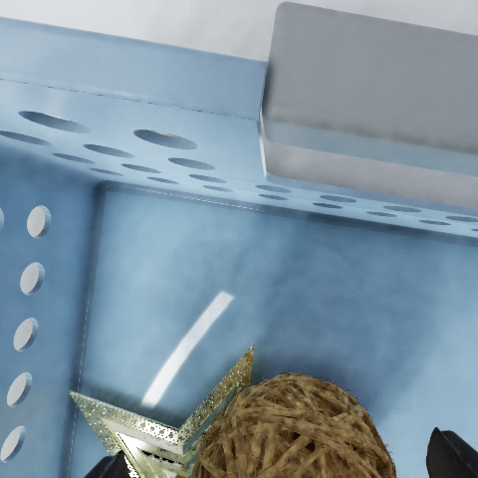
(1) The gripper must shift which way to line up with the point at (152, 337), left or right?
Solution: left
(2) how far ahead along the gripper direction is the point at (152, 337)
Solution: 3.8 centimetres
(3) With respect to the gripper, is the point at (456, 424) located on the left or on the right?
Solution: right
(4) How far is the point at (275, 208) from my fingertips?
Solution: 7.2 centimetres
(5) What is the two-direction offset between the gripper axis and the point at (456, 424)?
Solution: right: 6.1 centimetres / down: 2.1 centimetres
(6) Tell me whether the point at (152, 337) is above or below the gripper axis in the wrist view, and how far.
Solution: up: 1.0 centimetres
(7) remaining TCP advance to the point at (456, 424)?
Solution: 2.5 centimetres
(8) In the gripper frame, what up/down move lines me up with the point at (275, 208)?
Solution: up: 5.0 centimetres
